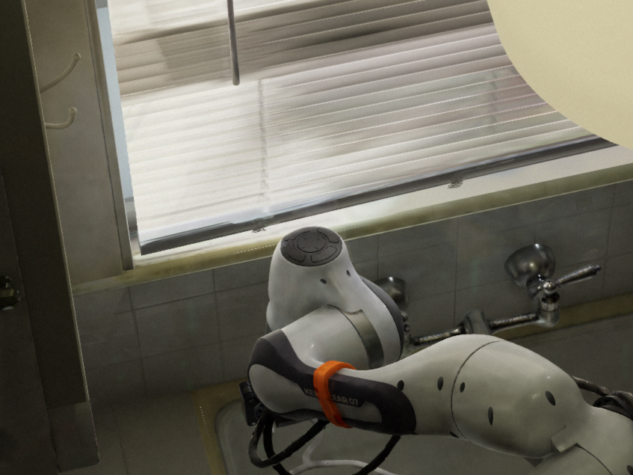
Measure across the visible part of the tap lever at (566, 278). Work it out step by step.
True size ≈ 8.4 cm
Opposite edges: (541, 288), (600, 267)
Size in the image = √((600 - 541)² + (288 - 267)²) = 63 px
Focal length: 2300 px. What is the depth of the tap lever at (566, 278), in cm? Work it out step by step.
Depth = focal length × true size / size in the image = 2300 × 8.4 / 63 = 306.7 cm
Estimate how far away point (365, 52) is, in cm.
271.6
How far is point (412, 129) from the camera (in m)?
2.85
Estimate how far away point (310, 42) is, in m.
2.68
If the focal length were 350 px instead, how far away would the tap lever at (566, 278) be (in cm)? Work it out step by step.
Depth = focal length × true size / size in the image = 350 × 8.4 / 63 = 46.7 cm
